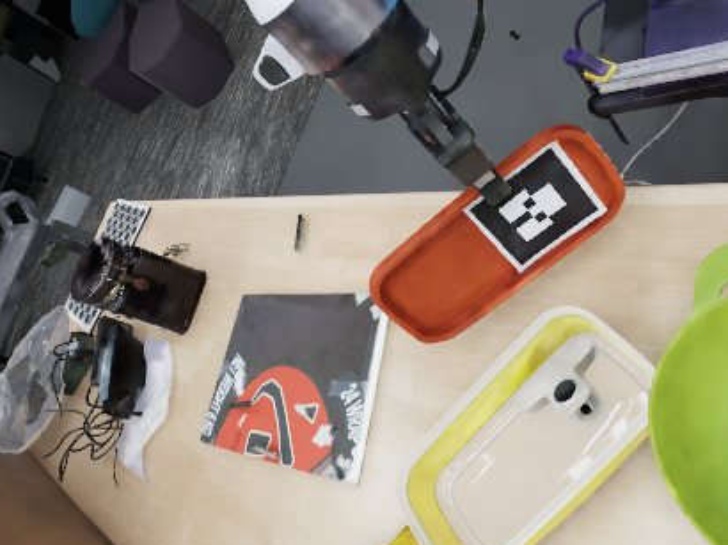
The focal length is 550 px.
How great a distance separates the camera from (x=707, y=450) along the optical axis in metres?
0.408

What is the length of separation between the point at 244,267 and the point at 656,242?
2.005 ft

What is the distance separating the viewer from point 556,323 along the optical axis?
48.6 centimetres

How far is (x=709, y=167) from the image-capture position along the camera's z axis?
1447 millimetres

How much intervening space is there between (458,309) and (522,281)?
6.6 cm

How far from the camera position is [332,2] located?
1.054 feet

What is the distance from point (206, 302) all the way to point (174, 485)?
0.935 feet

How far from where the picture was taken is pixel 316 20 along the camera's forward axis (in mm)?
327

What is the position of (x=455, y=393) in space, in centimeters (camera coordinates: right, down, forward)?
(9.4, 12.3, 58.1)

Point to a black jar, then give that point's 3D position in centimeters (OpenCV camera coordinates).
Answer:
[164, 306], at (-33.0, 5.3, 90.8)

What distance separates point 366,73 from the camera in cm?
35.8

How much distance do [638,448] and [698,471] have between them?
0.207 ft

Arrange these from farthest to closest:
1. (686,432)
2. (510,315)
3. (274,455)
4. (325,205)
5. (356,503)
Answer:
(325,205)
(274,455)
(356,503)
(510,315)
(686,432)

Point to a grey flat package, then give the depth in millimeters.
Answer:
(316, 370), 711 millimeters

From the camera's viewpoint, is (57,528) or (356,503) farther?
(57,528)

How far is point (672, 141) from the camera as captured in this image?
1534 millimetres

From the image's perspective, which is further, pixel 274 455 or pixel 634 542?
pixel 274 455

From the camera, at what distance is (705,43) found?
2.352ft

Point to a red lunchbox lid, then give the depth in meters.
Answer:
(444, 286), 0.524 meters

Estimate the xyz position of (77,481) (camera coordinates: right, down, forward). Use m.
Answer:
(-0.515, 0.371, 1.002)
